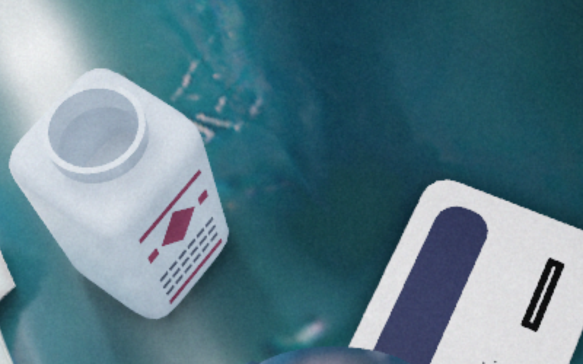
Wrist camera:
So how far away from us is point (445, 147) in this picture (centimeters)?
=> It's about 43.3 cm away.
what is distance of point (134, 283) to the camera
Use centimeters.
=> It's roughly 36.4 cm from the lens.
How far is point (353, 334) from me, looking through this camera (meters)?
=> Roughly 0.396 m.
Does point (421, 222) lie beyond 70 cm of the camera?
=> No
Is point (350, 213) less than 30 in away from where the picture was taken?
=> Yes
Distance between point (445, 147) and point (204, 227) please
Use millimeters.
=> Somewhere around 117 mm.
